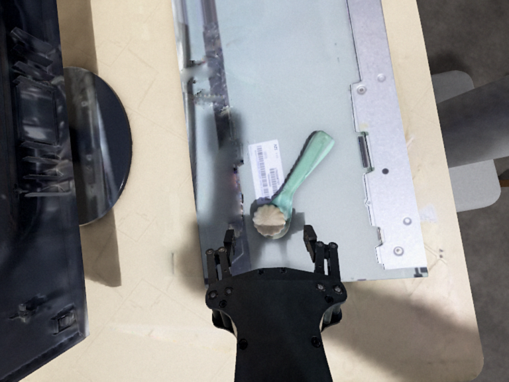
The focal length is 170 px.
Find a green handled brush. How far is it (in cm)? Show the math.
Location: (276, 220)
Edges: (261, 234), (333, 139)
Apparent span = sqrt((333 - 261)^2 + (234 - 139)^2) = 119 px
Actual span: about 13.6 cm
Depth = focal length * actual span / apparent span = 170 * 13.6 / 119 = 19.4 cm
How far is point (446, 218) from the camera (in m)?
0.23
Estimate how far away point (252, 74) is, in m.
0.23
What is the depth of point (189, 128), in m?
0.24
